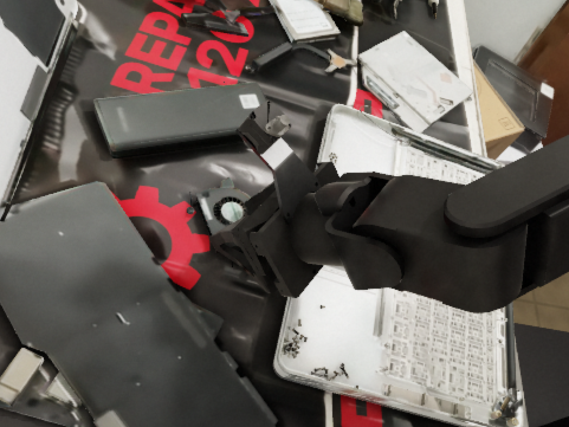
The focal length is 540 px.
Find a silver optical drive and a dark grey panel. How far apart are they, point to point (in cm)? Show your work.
Silver optical drive: pixel (398, 63), depth: about 68.7 cm
Dark grey panel: pixel (175, 381), depth: about 42.1 cm
Gap in the image plane: about 41.4 cm
Depth gap = 68.7 - 42.1 = 26.6 cm
Total distance = sqrt(gap in the image plane^2 + depth gap^2) = sqrt(41.4^2 + 26.6^2) = 49.2 cm
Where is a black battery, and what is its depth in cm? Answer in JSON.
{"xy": [120, 118], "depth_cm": 51.6}
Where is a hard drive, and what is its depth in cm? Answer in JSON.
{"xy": [298, 26], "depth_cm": 66.1}
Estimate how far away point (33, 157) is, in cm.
49.0
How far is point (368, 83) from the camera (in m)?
0.659
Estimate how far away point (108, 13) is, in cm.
59.5
